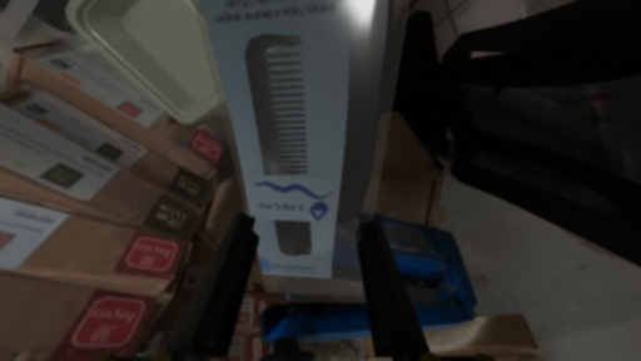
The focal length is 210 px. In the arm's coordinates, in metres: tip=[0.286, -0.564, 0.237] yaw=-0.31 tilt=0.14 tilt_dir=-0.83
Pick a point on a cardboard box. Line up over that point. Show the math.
Cardboard box: at (143, 260)
Spot straight below the gripper: (295, 88)
Gap right in the picture ≈ -0.169 m
Gap up in the picture ≈ -0.088 m
Picture right, in the arm's axes = (cos(yaw), sin(yaw)) = (cos(-0.31), sin(-0.31)) = (0.952, -0.305)
Picture up, in the arm's axes = (-sin(yaw), cos(yaw)) = (0.305, 0.952)
Move = gap right * picture right + gap up * picture up = -0.169 * (0.952, -0.305) + (-0.088) * (0.305, 0.952) = (-0.188, -0.032) m
New position = tip + move = (0.286, -0.564) + (-0.188, -0.032) = (0.098, -0.596) m
Distance to move = sqrt((-0.188)^2 + (-0.032)^2) = 0.191 m
Lined up before moving (within 0.02 m)? 0.191 >= 0.02, so no
